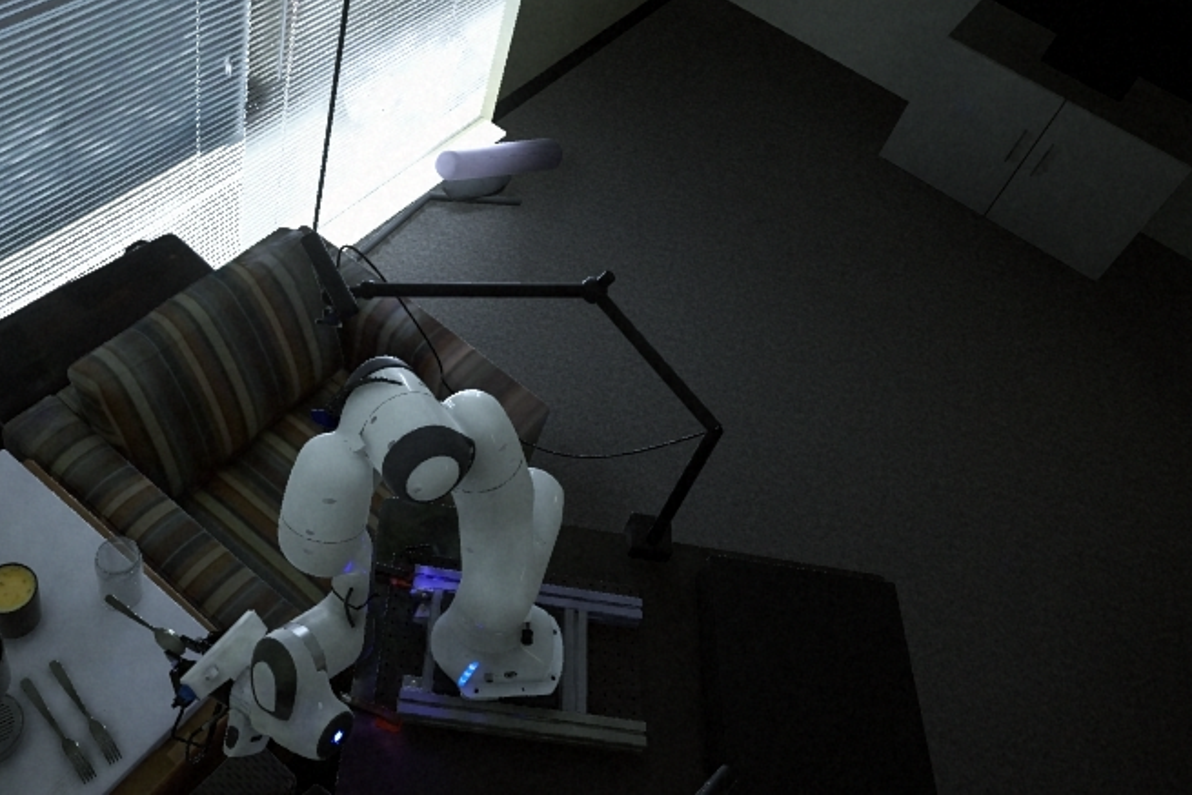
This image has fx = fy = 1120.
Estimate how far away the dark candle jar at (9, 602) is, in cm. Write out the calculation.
Actual span ≈ 12.3 cm
Opposite edges: (3, 564), (16, 638)
Span in the image = √((16 − 3)² + (638 − 564)²) = 75 px
Distance = focal length × actual span ÷ span in the image = 1120 × 12.3 ÷ 75 = 183.7 cm
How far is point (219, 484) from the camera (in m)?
2.37
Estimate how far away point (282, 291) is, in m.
2.40
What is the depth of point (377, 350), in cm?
258.3
